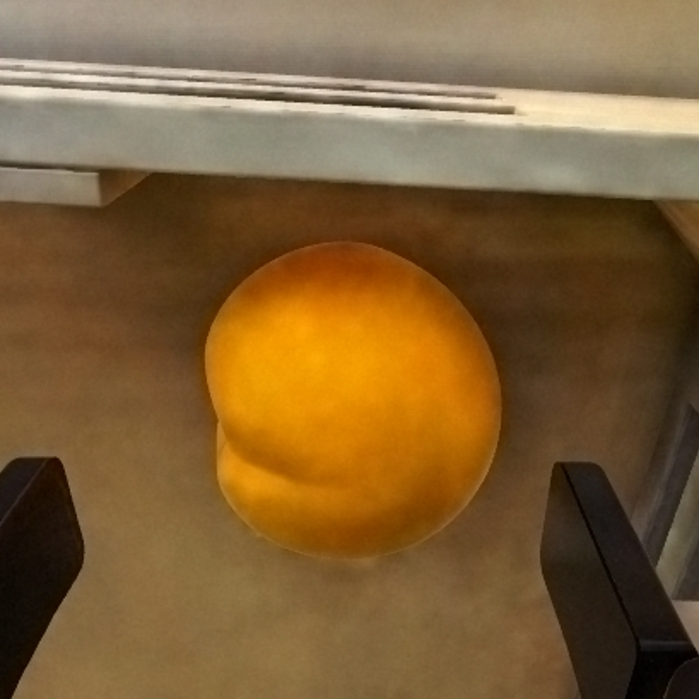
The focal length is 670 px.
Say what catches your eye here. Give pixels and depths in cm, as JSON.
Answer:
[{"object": "round fruit", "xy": [352, 448], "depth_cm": 10.6}]

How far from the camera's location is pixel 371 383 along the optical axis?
0.348 feet

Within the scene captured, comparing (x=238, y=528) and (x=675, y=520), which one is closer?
(x=675, y=520)

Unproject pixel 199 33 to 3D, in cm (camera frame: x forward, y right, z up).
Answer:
(13.9, -2.9, 6.2)

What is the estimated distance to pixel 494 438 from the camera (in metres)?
0.12

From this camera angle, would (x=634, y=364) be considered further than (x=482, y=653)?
No

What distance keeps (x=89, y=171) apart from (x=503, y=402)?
0.356ft

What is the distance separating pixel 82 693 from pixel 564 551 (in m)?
0.20

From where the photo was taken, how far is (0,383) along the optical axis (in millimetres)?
169

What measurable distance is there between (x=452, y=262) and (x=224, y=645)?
142 millimetres

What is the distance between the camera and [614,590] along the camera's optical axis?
0.07 meters

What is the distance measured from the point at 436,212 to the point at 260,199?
3.8cm

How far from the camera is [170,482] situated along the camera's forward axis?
18.1cm

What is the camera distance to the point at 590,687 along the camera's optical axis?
0.08 meters

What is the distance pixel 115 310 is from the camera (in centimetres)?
16.0

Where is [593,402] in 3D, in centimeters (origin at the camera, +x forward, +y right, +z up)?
(16.5, 6.1, -1.4)

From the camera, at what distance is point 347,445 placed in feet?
0.35

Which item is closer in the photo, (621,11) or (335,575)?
(621,11)
